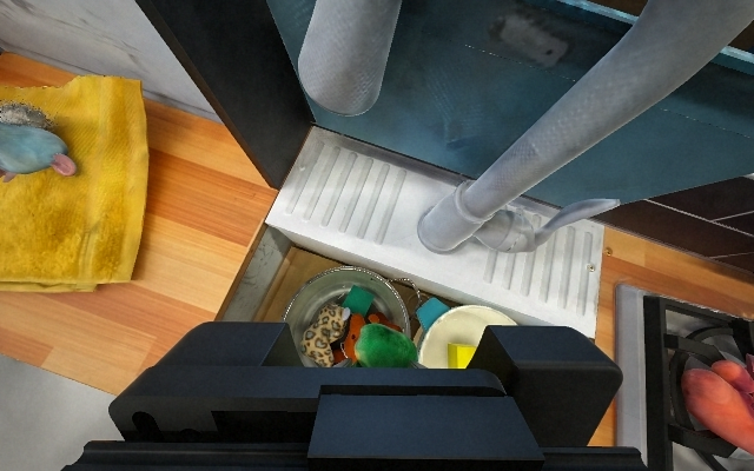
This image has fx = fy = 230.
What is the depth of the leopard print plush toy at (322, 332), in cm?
25.2
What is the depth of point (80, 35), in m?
0.19
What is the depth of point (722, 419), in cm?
16.3
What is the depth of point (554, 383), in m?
0.04
